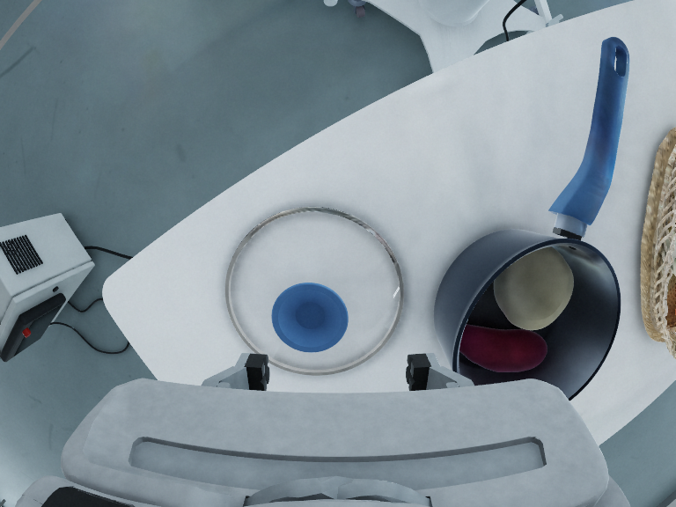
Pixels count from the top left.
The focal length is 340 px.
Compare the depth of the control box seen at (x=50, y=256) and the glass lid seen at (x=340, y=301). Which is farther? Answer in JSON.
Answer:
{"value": "control box"}
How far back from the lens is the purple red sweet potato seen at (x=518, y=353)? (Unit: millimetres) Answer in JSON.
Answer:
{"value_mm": 290}
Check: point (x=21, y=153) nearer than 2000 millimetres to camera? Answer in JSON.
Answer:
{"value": true}
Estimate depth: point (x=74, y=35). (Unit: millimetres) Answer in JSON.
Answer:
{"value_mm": 868}
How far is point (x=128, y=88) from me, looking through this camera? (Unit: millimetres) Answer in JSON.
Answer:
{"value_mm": 939}
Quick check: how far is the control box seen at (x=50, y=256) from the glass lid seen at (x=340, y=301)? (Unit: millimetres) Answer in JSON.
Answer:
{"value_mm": 1128}
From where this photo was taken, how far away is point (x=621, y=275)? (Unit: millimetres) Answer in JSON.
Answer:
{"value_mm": 319}
